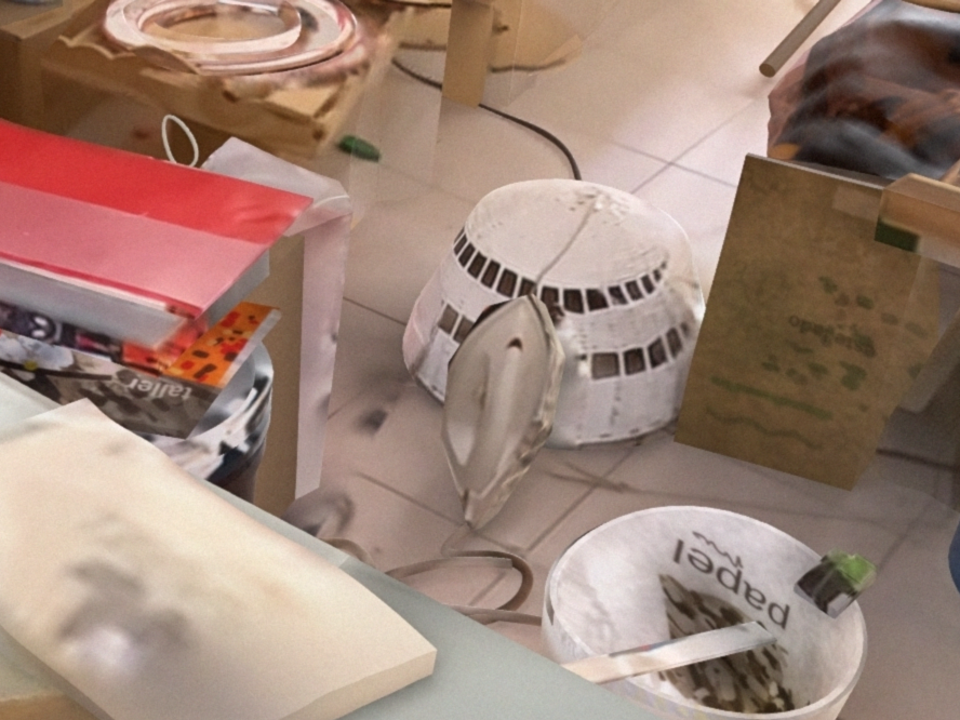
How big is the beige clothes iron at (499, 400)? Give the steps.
Actual span ~ 25.4 cm
Endpoints: (474, 530), (519, 297)
Span in the image = sqrt((519 - 474)**2 + (530 - 297)**2) = 237 px
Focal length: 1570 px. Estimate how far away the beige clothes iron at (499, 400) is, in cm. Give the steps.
Distance from the camera = focal length * actual span / span in the image = 1570 * 25.4 / 237 = 168.3 cm
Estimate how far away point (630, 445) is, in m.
1.840
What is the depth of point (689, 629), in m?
1.348
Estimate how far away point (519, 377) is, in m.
1.641
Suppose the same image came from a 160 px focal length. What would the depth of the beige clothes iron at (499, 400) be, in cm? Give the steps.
Distance from the camera = focal length * actual span / span in the image = 160 * 25.4 / 237 = 17.1 cm
